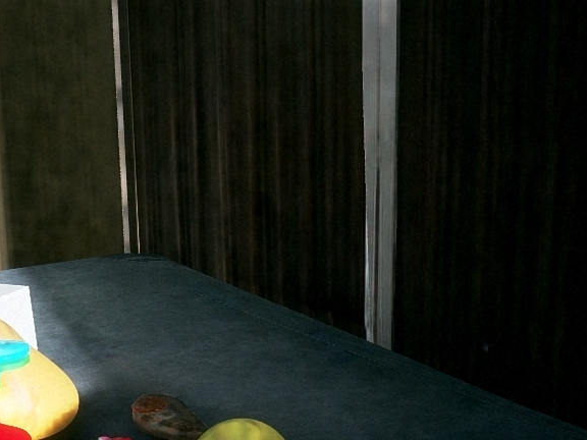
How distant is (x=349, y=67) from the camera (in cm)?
89.2

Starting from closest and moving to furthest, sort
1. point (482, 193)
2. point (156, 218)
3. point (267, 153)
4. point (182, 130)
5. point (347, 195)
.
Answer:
1. point (482, 193)
2. point (347, 195)
3. point (267, 153)
4. point (182, 130)
5. point (156, 218)

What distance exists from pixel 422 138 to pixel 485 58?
0.12m

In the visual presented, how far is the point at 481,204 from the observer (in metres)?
0.77

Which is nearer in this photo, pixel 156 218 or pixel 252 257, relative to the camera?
pixel 252 257

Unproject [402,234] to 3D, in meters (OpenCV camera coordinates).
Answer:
(0.129, 0.018, 0.873)

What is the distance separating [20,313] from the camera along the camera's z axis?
0.71 meters

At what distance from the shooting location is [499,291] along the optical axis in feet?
2.50

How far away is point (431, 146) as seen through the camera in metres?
0.82

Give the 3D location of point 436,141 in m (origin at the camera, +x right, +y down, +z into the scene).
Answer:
(0.157, -0.087, 0.812)

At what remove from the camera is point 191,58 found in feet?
3.55

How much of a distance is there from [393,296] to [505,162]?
232 millimetres

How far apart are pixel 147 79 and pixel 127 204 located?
8.60 inches

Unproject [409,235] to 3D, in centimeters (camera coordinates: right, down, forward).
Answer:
(13.5, 1.9, 86.3)

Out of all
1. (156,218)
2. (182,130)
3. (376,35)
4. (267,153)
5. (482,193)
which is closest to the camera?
(482,193)

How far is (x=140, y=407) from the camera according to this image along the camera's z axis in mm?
561

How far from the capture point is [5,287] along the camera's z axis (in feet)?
2.35

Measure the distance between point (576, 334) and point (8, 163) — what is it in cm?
96.5

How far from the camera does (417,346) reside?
0.87m

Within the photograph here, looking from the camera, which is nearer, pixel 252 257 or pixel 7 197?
pixel 252 257

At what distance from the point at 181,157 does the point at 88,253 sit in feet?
0.94

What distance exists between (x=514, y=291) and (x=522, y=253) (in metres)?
0.04
